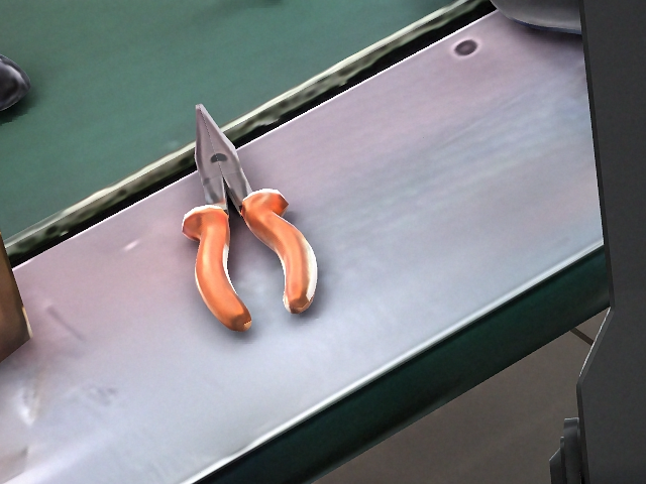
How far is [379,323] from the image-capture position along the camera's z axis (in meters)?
1.374

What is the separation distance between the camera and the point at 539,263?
4.557 feet

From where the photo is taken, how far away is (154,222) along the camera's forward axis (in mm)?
1467

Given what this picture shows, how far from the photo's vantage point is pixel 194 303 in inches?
55.51

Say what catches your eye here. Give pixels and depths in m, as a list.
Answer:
- orange handled pliers [220, 151]: 1.476 m

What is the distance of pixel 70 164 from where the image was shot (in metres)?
1.553

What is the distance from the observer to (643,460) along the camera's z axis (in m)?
1.078

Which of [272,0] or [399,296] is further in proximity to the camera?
[272,0]

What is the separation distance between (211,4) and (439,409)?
3.281ft

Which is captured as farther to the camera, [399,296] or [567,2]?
[567,2]

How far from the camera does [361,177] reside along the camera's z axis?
57.75 inches

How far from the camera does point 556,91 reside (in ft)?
4.913

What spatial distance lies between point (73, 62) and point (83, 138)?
0.248 ft

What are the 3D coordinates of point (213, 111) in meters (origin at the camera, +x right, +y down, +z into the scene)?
(-0.057, -0.068, 1.569)

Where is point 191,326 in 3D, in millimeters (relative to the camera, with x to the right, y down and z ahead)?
(-61, 39, 1396)

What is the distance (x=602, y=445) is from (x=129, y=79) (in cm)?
58.7

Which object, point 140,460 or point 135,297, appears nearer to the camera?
point 140,460

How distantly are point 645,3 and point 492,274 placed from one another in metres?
0.335
